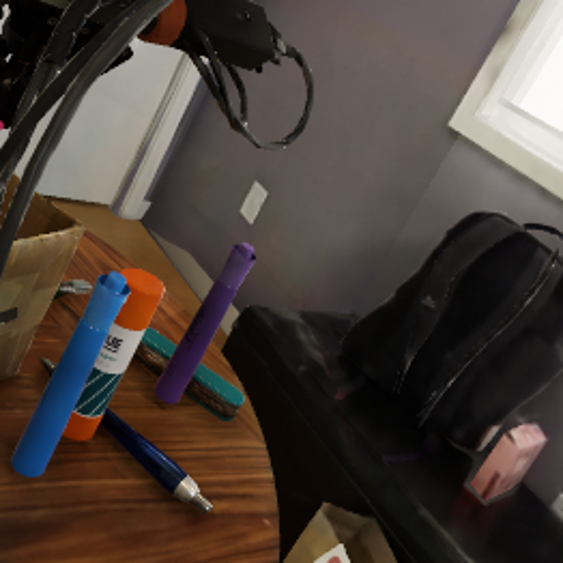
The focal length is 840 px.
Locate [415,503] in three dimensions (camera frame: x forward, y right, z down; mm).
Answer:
(1682, 254, 419)

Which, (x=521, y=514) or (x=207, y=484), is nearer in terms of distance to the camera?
(x=207, y=484)

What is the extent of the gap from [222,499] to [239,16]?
0.288 meters

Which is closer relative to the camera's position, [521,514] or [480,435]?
[521,514]

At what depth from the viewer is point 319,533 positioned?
5.443 feet

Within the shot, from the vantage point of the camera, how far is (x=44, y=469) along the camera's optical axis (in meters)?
0.448

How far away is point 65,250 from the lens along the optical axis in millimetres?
471

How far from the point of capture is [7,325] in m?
0.464

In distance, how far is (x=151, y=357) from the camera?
0.588m

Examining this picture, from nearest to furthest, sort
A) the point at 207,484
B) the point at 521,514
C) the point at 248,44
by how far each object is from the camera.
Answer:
the point at 248,44 → the point at 207,484 → the point at 521,514

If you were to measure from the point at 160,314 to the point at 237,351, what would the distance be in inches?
54.37

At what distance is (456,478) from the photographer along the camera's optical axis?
1.832 meters

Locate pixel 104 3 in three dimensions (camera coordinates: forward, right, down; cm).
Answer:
(39.2, -8.7, -13.6)

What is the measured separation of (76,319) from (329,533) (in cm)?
114.6

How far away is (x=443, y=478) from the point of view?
71.11 inches

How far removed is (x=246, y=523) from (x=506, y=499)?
1468 millimetres

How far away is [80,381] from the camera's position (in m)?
0.423

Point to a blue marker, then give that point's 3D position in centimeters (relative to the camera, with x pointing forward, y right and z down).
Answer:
(80, 366), at (41.8, -10.0, 4.1)

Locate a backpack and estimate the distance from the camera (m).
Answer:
(452, 353), 1.941 m
